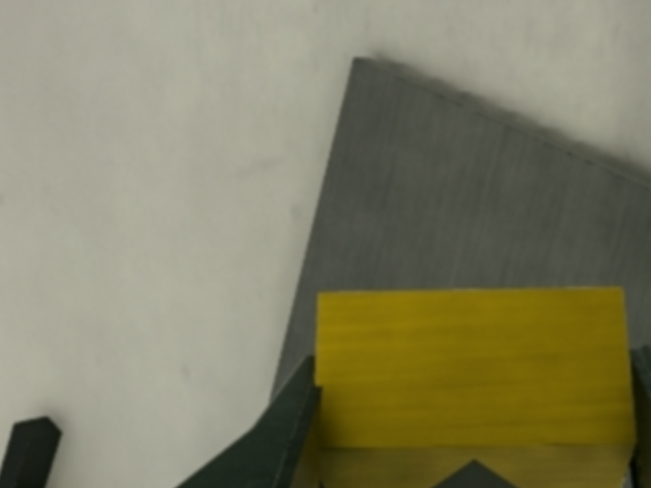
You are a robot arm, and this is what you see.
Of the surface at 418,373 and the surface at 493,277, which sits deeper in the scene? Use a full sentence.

When the surface at 418,373 and the surface at 493,277 are compared by camera distance, the farther is the surface at 493,277.

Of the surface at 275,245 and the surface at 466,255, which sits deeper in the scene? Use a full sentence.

When the surface at 275,245 and the surface at 466,255 are compared by camera distance, the farther is the surface at 275,245.

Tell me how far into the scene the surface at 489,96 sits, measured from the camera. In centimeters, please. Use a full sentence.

In camera coordinates, the surface at 489,96 has a depth of 39.0 cm.

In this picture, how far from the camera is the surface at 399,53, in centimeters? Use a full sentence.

The estimated depth of the surface at 399,53 from the camera is 41.3 cm.

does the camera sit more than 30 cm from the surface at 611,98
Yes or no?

yes

